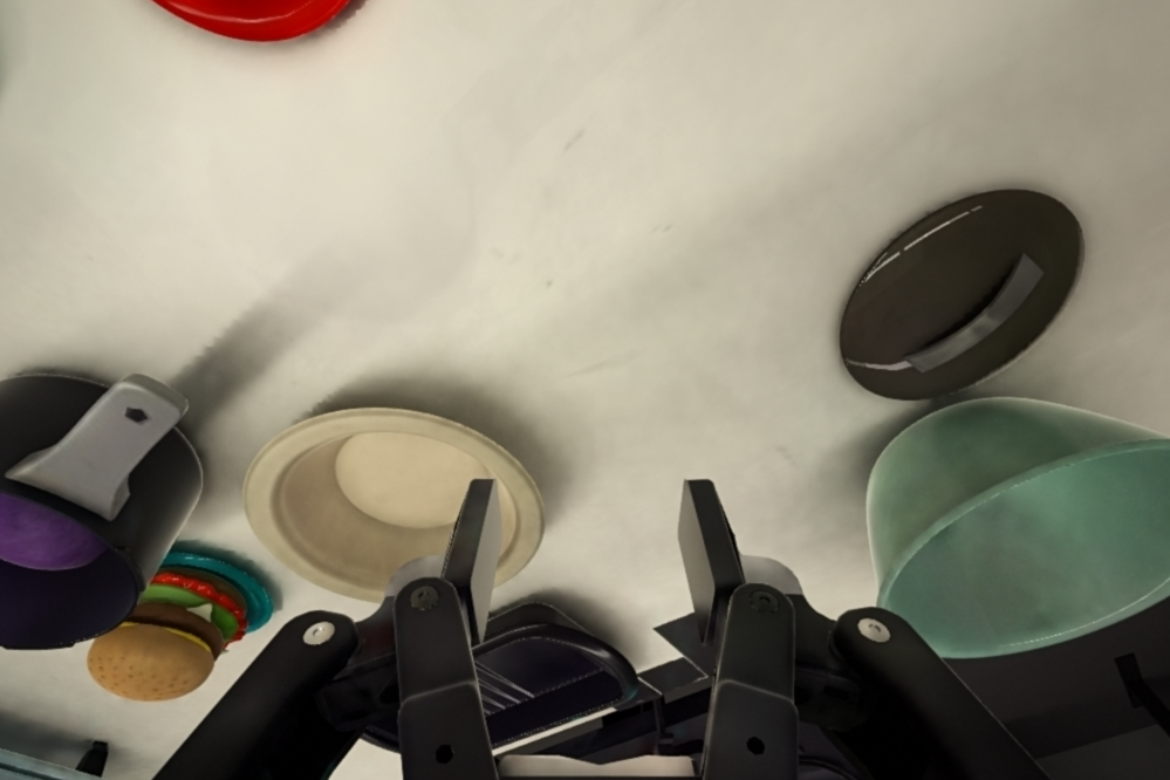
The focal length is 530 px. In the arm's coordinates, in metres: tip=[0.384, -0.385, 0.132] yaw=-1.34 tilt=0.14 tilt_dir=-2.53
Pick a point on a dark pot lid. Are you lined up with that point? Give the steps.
Dark pot lid: pixel (922, 291)
Where the gripper would land: (571, 292)
Offset right in the image ≈ 0.164 m
Offset up in the image ≈ 0.002 m
Image right, in the arm's axes = (cos(yaw), sin(yaw)) = (cos(-1.34), sin(-1.34)) = (0.229, -0.973)
Image up, in the arm's axes = (-sin(yaw), cos(yaw)) = (0.973, 0.229)
Move = offset right · image right + offset up · image up = 0.164 · (0.229, -0.973) + 0.002 · (0.973, 0.229) = (0.040, -0.159) m
New position = tip + move = (0.384, -0.385) + (0.040, -0.159) = (0.424, -0.544) m
Distance to move = √(0.040² + (-0.159)²) = 0.164 m
Lined up (within 0.02 m)? 0.164 ≥ 0.02, so no
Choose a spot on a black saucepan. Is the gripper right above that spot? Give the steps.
Black saucepan: pixel (91, 457)
Where the gripper would land: (571, 292)
Offset right in the image ≈ -0.192 m
Offset up in the image ≈ -0.031 m
Image right, in the arm's axes = (cos(yaw), sin(yaw)) = (cos(-1.34), sin(-1.34)) = (0.229, -0.973)
Image up, in the arm's axes = (-sin(yaw), cos(yaw)) = (0.973, 0.229)
Move = offset right · image right + offset up · image up = -0.192 · (0.229, -0.973) + (-0.031) · (0.973, 0.229) = (-0.074, 0.180) m
New position = tip + move = (0.384, -0.385) + (-0.074, 0.180) = (0.310, -0.205) m
Distance to move = √((-0.074)² + 0.180²) = 0.195 m
Lined up (within 0.02 m)? 0.195 ≥ 0.02, so no
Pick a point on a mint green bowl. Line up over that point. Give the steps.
Mint green bowl: pixel (1115, 535)
Where the gripper would land: (571, 292)
Offset right in the image ≈ 0.301 m
Offset up in the image ≈ -0.128 m
Image right, in the arm's axes = (cos(yaw), sin(yaw)) = (cos(-1.34), sin(-1.34)) = (0.229, -0.973)
Image up, in the arm's axes = (-sin(yaw), cos(yaw)) = (0.973, 0.229)
Move = offset right · image right + offset up · image up = 0.301 · (0.229, -0.973) + (-0.128) · (0.973, 0.229) = (-0.056, -0.322) m
New position = tip + move = (0.384, -0.385) + (-0.056, -0.322) = (0.328, -0.707) m
Distance to move = √((-0.056)² + (-0.322)²) = 0.327 m
Lined up to begin with (within 0.02 m)? 0.327 ≥ 0.02, so no
